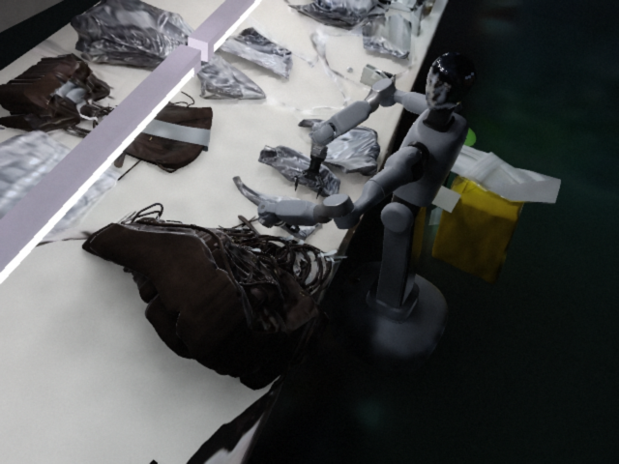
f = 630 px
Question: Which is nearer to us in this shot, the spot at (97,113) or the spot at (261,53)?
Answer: the spot at (97,113)

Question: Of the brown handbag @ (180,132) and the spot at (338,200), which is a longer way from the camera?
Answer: the brown handbag @ (180,132)

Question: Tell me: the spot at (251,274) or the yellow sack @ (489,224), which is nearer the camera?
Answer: the spot at (251,274)

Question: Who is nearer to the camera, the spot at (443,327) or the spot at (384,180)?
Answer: the spot at (384,180)

